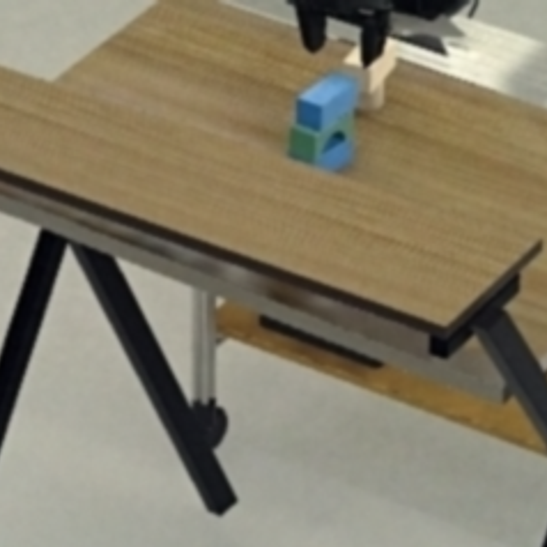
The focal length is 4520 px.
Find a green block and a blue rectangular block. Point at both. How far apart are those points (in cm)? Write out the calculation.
Green block: pixel (311, 139), depth ≈ 422.8 cm
Blue rectangular block: pixel (313, 102), depth ≈ 421.6 cm
Gap in the image plane ≈ 3.4 cm
Depth gap = 422.8 - 421.6 = 1.2 cm
Distance = √(gap in the image plane² + depth gap²) = √(3.4² + 1.2²) = 3.6 cm
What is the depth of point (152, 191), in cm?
400.5
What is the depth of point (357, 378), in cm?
496.4
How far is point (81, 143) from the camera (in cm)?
407.2
